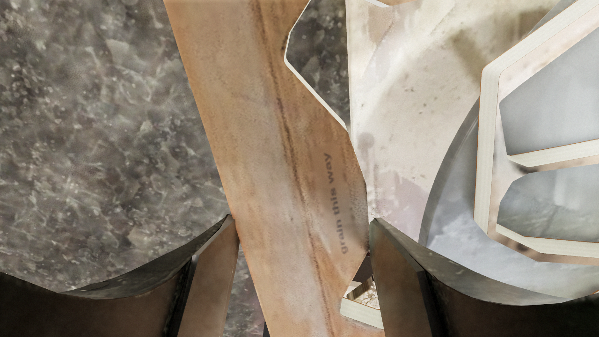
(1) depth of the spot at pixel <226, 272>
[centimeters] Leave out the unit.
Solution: 12.6
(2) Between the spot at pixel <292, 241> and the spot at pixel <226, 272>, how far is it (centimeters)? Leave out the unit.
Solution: 3.1
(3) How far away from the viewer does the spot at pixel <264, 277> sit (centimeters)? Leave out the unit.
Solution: 15.2
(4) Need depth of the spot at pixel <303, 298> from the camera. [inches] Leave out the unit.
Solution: 6.1
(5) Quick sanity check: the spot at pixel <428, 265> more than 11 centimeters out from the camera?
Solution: No
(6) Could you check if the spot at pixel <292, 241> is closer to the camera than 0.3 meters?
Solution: Yes
